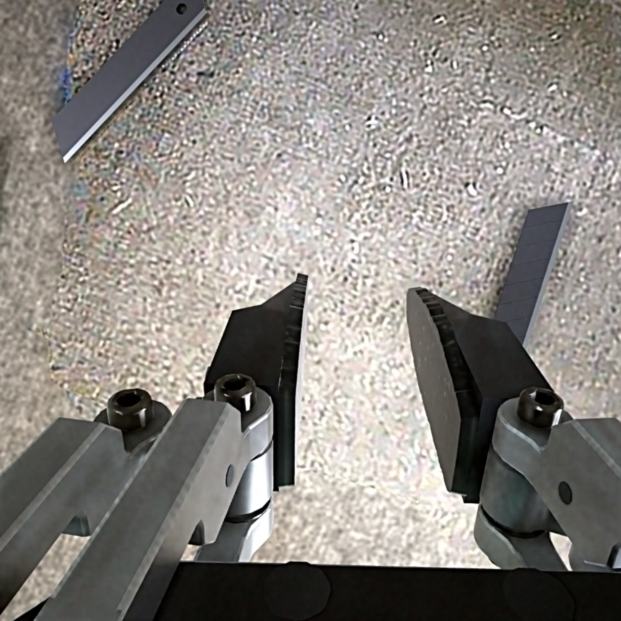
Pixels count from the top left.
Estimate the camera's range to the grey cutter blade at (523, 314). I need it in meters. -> The grey cutter blade at (523, 314) sits about 0.240 m away.
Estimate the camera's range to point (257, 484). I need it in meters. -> Approximately 0.074 m.
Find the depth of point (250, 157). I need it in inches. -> It's roughly 9.7 in from the lens.
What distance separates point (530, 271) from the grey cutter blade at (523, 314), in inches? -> Somewhere around 0.8 in.
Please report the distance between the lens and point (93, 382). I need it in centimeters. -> The depth is 24.6 cm.
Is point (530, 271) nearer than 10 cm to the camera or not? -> No.
